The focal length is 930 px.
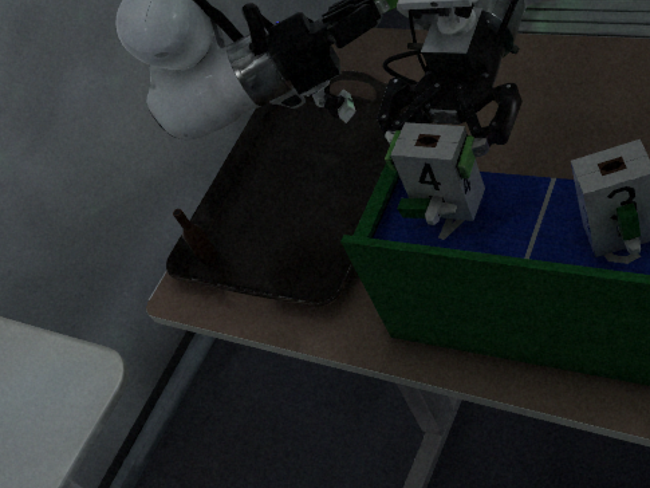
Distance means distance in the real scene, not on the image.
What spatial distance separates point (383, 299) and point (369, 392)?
1.140 metres

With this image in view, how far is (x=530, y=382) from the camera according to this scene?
106.1 cm

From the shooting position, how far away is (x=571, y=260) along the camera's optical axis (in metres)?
0.939

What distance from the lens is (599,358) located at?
39.52 inches

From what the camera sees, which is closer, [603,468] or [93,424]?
[93,424]

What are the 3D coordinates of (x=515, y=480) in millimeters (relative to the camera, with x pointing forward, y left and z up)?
(1941, -397, -493)

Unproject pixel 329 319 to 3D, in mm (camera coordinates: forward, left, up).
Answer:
(1210, -5, -98)

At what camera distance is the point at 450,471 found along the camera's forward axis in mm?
2001

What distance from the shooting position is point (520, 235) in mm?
979

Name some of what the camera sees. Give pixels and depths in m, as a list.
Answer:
- brown bottle (192, 231): 1.285 m
- rack (544, 306): 0.960 m
- small green block (622, 213): 0.869 m
- off-white rectangular block (635, 150): 0.868 m
- white rectangular block (410, 156): 0.934 m

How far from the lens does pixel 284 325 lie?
1.228 m

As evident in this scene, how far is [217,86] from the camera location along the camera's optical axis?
1.179 metres

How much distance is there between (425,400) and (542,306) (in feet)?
3.085

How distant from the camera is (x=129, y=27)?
110.2cm

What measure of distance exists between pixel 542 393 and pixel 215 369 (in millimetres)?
1440

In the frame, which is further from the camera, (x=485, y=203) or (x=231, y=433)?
(x=231, y=433)

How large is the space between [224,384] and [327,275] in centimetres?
116.4
